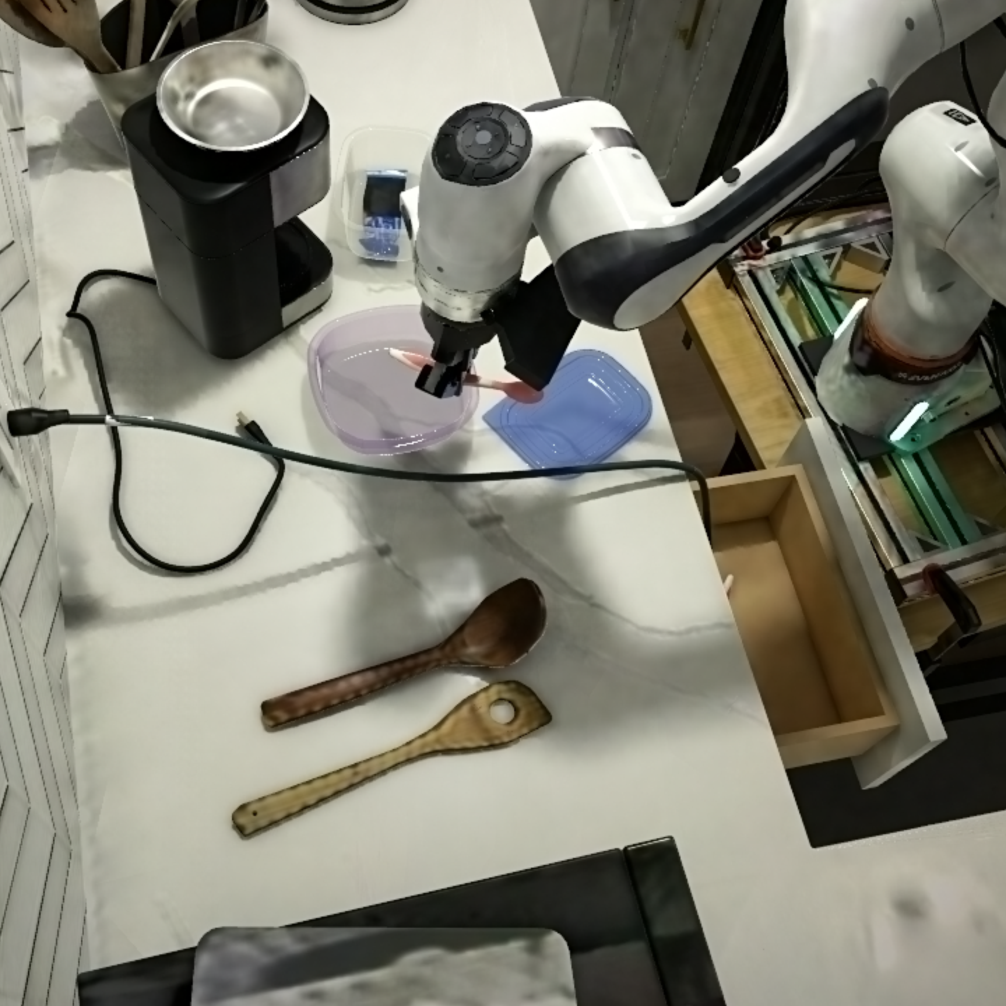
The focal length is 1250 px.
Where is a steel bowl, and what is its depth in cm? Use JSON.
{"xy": [222, 102], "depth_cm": 114.6}
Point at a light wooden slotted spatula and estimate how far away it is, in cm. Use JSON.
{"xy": [530, 714], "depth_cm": 115.4}
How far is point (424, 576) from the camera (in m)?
1.217
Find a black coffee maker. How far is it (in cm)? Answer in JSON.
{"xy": [236, 291], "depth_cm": 122.0}
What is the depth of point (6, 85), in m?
1.355
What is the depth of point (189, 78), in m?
1.137
